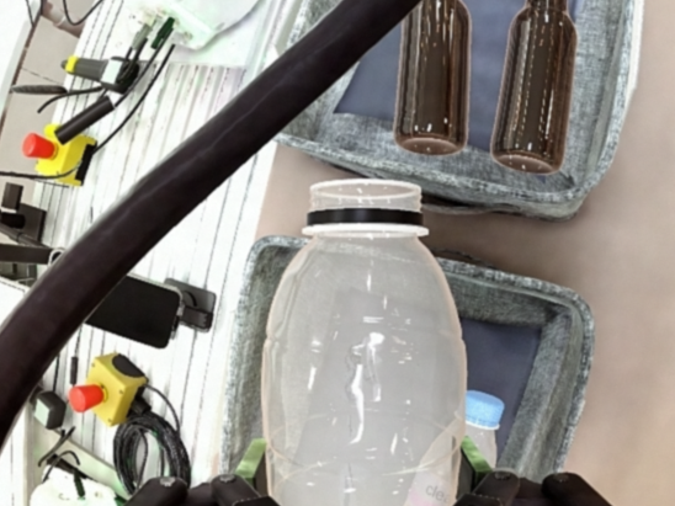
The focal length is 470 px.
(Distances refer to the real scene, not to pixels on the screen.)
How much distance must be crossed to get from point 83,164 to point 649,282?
70.7cm

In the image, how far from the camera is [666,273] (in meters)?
0.291

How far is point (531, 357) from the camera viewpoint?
0.316 meters

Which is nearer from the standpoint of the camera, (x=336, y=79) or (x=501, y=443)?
(x=336, y=79)

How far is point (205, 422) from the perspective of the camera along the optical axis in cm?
55.4

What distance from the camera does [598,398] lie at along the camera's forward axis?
30.1 centimetres

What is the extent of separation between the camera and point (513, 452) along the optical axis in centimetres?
31.2

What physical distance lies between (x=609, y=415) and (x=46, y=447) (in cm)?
79.2

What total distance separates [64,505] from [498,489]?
675mm

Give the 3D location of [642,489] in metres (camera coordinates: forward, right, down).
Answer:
(0.284, 0.242, 0.188)

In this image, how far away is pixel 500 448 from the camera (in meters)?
0.318

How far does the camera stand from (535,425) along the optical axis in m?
0.301

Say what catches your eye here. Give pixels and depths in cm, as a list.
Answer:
- small box (47, 403): 59.4 cm
- brown glass bottle (441, 17): 29.4 cm
- phone stand (189, 309): 54.6 cm
- emergency stop button (112, 379): 53.6 cm

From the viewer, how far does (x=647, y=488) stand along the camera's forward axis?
0.927 feet

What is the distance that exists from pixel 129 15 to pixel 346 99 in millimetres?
462

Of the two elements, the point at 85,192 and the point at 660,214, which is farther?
the point at 85,192

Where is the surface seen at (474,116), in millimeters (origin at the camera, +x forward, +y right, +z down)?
(336, 104, -105)

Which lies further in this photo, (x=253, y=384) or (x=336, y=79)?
(x=253, y=384)
